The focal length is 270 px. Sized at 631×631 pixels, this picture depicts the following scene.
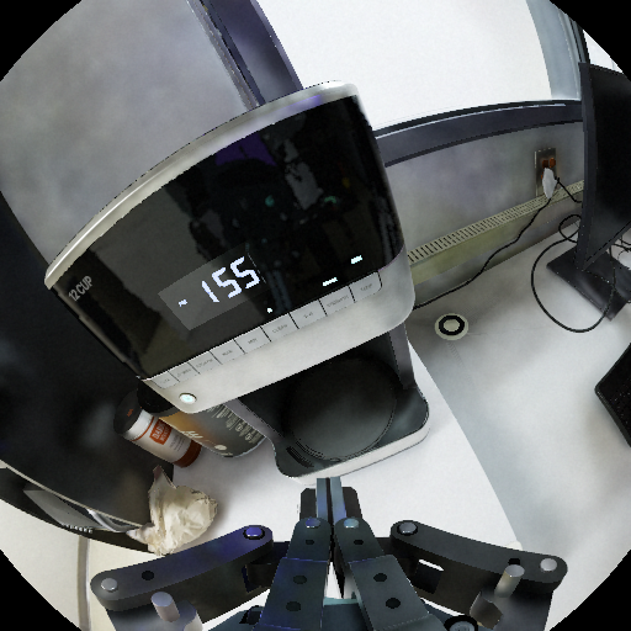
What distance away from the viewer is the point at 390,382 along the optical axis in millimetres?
333

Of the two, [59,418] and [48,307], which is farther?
[48,307]

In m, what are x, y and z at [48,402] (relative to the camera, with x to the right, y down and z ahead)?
(-0.379, 0.123, 0.235)

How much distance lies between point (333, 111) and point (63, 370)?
1.562 ft

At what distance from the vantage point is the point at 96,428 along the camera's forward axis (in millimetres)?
303

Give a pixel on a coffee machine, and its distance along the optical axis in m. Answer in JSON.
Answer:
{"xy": [208, 239], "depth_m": 0.103}

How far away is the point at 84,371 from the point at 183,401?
343 millimetres

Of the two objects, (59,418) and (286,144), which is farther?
(59,418)

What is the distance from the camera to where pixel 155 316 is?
0.12 metres

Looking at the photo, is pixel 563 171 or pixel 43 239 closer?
pixel 43 239

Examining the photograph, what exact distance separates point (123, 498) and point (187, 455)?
0.469 ft

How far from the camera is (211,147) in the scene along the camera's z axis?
0.268ft

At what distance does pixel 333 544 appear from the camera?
0.241 feet

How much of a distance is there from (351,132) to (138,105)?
351mm

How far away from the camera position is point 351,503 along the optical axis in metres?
0.09

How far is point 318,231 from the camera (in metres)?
0.11

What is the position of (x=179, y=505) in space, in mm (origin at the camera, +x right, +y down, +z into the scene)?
(-196, 274, 287)

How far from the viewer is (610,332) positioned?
34.0 centimetres
